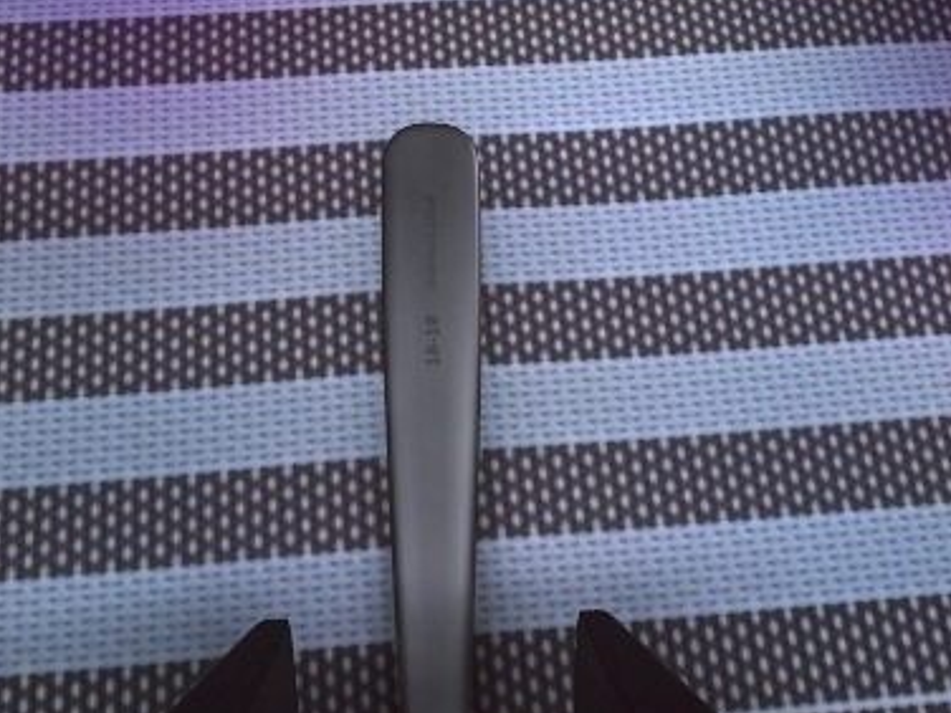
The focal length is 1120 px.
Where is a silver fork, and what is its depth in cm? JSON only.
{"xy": [436, 279], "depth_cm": 14.4}
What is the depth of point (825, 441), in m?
0.143
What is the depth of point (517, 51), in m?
0.159
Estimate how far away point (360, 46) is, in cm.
15.8
